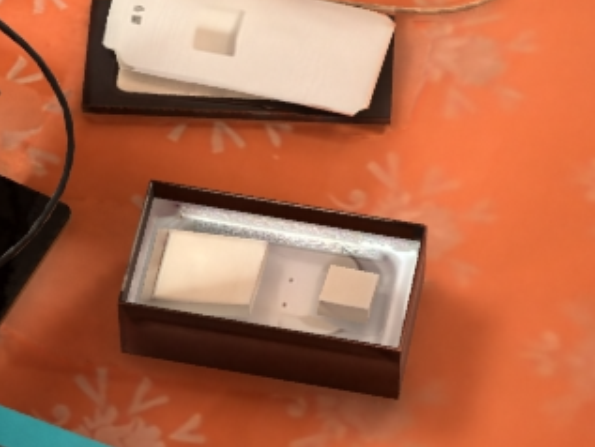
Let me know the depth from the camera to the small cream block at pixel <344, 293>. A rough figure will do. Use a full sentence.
In this image, the depth of the small cream block at pixel <344, 293> is roughly 233 centimeters.
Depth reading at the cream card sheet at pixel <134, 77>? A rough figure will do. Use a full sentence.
The distance from the camera to the cream card sheet at pixel <134, 77> is 246 centimeters.
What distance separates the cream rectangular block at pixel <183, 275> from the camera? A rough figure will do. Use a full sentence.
Measured from the camera, the cream rectangular block at pixel <183, 275> is 233 centimeters away.
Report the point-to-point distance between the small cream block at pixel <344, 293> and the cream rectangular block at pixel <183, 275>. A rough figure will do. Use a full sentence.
The direct distance between the small cream block at pixel <344, 293> and the cream rectangular block at pixel <183, 275> works out to 10 centimeters.
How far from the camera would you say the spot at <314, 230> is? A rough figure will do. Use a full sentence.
The spot at <314, 230> sits 236 centimeters from the camera.
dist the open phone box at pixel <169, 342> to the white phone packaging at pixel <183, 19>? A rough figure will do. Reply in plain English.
Straight-line distance, the open phone box at pixel <169, 342> to the white phone packaging at pixel <183, 19>: 25 centimeters.
